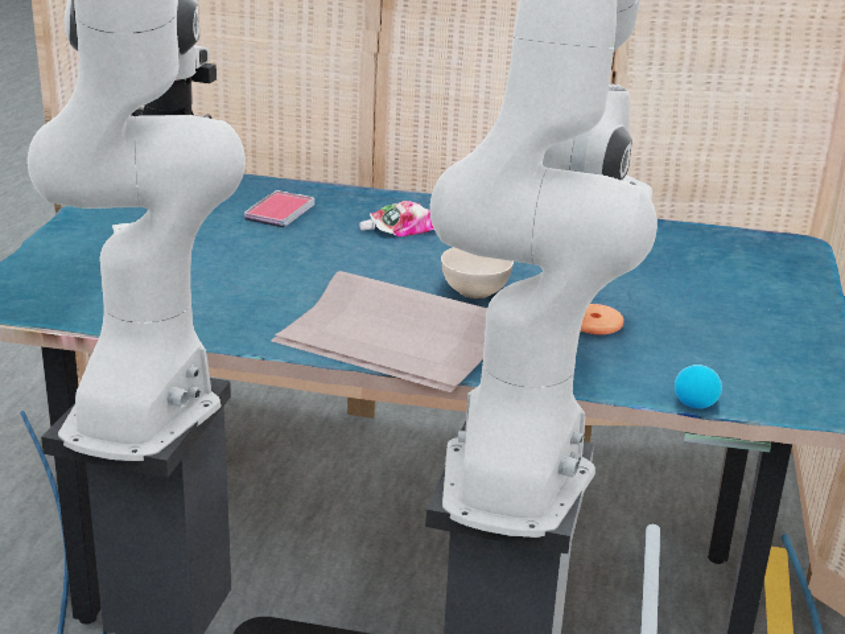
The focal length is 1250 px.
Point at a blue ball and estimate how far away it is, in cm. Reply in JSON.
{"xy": [696, 379], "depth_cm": 170.4}
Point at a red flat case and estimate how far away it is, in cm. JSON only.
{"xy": [267, 210], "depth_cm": 226.6}
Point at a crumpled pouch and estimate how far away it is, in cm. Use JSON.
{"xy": [391, 219], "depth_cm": 223.1}
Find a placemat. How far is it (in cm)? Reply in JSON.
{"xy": [387, 338], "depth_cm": 187.1}
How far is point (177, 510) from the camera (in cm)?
166.0
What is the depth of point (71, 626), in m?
2.310
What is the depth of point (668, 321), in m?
1.965
